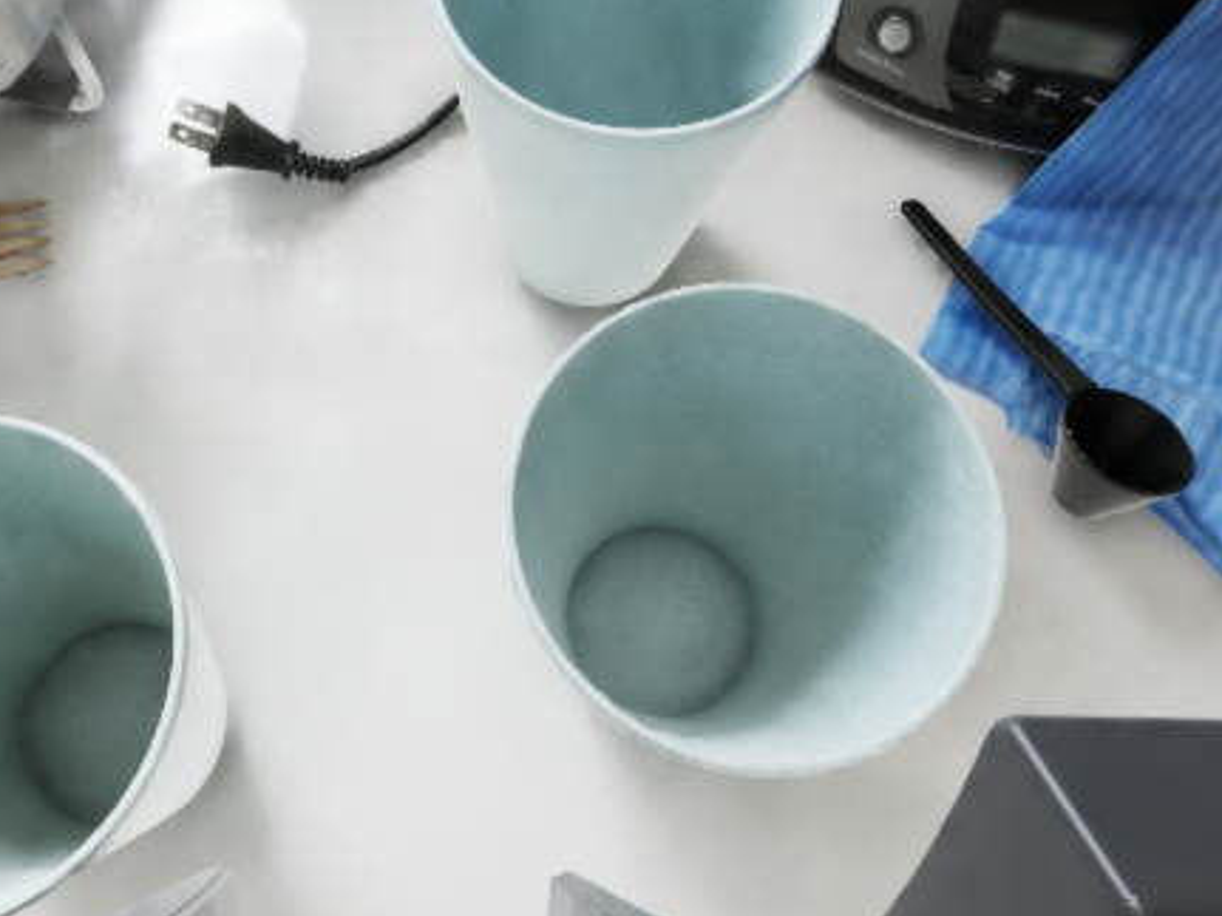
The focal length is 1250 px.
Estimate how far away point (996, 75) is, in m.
0.371
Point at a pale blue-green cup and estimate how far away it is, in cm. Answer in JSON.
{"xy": [775, 511], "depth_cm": 30.8}
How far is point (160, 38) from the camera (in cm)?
41.8
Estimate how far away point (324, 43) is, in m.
0.415
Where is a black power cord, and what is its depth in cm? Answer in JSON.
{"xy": [262, 148], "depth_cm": 37.5}
